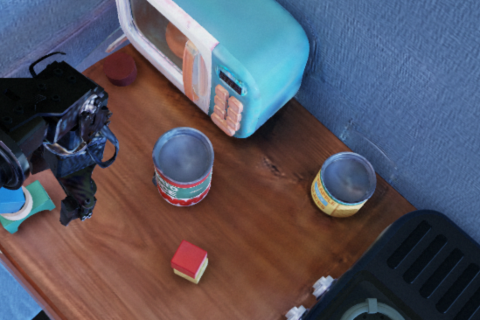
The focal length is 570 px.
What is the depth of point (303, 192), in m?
0.714
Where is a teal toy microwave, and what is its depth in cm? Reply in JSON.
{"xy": [250, 44], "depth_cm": 59.7}
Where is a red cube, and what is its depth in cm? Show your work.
Pixel: (183, 256)
Edges: (175, 252), (201, 265)
Span in the image = √((201 − 175)² + (265 − 252)²) = 29 px
Real span ≈ 3.2 cm
Depth = focal length × real span / span in the image = 570 × 3.2 / 29 = 62.9 cm
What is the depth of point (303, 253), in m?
0.692
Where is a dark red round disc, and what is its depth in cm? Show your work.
Pixel: (115, 67)
Edges: (113, 53), (126, 85)
Span in the image = √((126 − 113)² + (85 − 53)²) = 35 px
Real span ≈ 4.6 cm
Depth = focal length × real span / span in the image = 570 × 4.6 / 35 = 74.9 cm
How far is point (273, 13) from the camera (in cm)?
61.0
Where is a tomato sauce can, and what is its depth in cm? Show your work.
Pixel: (181, 178)
Edges: (154, 166), (212, 166)
Span in the image = 212 − 154 = 58 px
Real span ≈ 6.3 cm
Depth = focal length × real span / span in the image = 570 × 6.3 / 58 = 61.9 cm
